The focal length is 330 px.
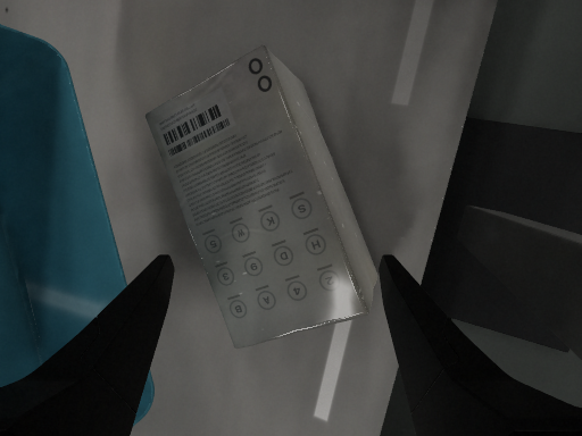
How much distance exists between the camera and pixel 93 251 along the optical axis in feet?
0.708

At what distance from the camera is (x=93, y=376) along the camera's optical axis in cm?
9.1

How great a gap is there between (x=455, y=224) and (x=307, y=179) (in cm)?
86.8

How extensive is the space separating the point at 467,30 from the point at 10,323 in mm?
376

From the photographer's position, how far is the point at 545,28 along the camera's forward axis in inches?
32.87

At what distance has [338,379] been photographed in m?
0.285

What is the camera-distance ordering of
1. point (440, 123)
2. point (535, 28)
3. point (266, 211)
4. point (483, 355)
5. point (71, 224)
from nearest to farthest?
point (483, 355), point (266, 211), point (71, 224), point (440, 123), point (535, 28)

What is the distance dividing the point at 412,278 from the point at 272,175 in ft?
0.344

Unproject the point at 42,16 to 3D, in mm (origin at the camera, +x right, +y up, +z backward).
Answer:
(-259, 211, -344)

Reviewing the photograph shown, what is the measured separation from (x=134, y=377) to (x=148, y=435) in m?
0.325

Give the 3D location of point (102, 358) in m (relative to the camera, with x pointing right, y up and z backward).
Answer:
(-0.054, -0.040, -0.094)

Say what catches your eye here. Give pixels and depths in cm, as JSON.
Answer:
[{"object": "white box", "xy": [239, 224], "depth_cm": 20.6}]

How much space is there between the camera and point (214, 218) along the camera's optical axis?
0.691ft

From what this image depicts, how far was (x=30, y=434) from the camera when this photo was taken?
7.1 cm

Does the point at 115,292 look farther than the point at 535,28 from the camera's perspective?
No

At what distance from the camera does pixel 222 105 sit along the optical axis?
201 mm

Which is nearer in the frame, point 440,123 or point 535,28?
point 440,123

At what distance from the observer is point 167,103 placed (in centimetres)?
21.2
